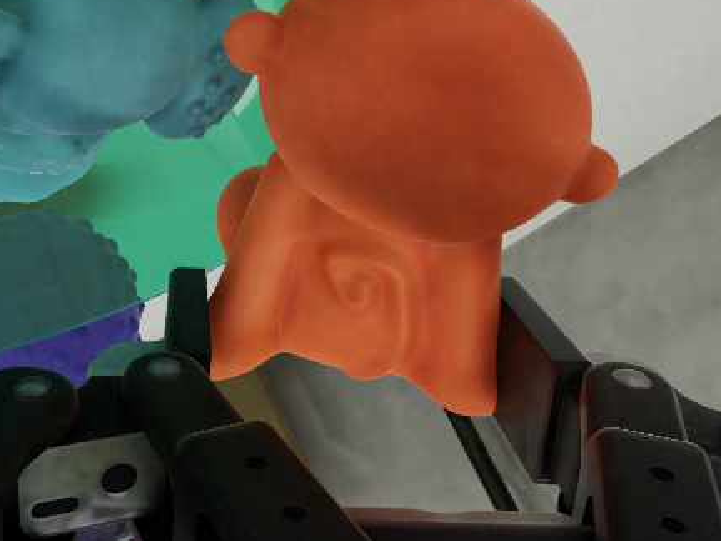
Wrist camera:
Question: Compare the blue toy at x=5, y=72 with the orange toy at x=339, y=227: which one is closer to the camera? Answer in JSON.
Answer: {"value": "blue toy"}

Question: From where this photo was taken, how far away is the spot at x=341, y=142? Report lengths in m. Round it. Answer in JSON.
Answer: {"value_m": 0.12}

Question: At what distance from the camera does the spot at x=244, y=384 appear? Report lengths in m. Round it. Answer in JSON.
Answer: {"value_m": 1.38}

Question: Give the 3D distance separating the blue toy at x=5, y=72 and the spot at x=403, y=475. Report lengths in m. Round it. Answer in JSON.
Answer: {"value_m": 1.40}

